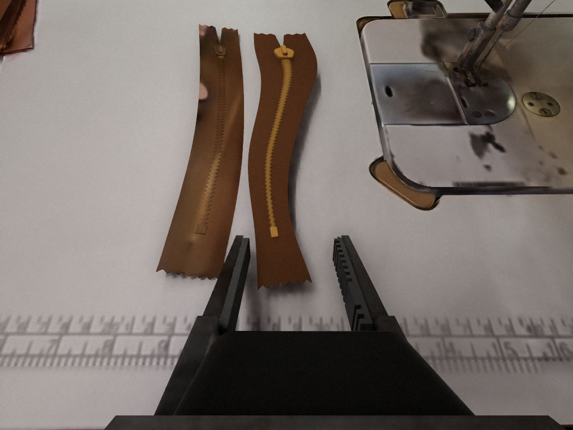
dist the brown zipper near <295, 59> to the sewing machine slide plate near <413, 83>?
=> 9 centimetres
Say which is nearer to the lens: the brown zipper near <295, 59> or the spot at pixel <216, 264>.
=> The spot at pixel <216, 264>
Is the separation between the sewing machine slide plate near <413, 83> and the camera under 50 centimetres? Return a boolean.
=> True
Please report the distance between the lens and the spot at pixel <569, 130>.
=> 18 centimetres
Need depth of the spot at pixel <522, 77> from the camera.
=> 21 centimetres
In terms of depth, which comes first from the camera: the spot at pixel <406, 30> or the spot at pixel <298, 59>?
=> The spot at pixel <298, 59>
Distance of the spot at pixel <400, 70> from the lens?
=> 21 centimetres
